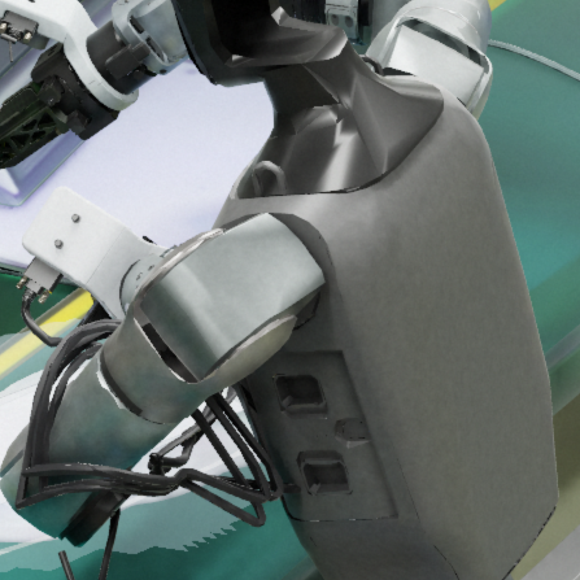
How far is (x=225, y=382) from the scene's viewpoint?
2969 mm

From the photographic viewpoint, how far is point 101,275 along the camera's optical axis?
3298 mm

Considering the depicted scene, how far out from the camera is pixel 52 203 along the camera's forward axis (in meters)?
3.31

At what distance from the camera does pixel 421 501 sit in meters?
3.05

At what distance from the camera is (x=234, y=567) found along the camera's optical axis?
324.7 cm

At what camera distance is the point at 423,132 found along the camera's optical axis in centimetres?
305.2

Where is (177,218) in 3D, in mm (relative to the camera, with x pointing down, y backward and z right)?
(-51, -3667, -81)

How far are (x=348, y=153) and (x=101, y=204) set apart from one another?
70.0cm

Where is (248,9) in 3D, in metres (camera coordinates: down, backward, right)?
(-0.169, -3.084, -0.025)

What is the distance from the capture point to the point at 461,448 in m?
3.07

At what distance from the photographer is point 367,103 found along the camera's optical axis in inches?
119.33

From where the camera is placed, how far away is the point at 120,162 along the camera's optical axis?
12.294 feet

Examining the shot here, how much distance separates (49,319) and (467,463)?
548mm

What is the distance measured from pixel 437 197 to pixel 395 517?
193 millimetres

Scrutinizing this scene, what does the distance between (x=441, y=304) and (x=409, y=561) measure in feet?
0.54

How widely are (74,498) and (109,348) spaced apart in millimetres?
111

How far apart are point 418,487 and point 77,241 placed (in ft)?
1.19

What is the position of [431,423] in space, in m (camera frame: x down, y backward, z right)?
(0.080, -3.040, 0.084)
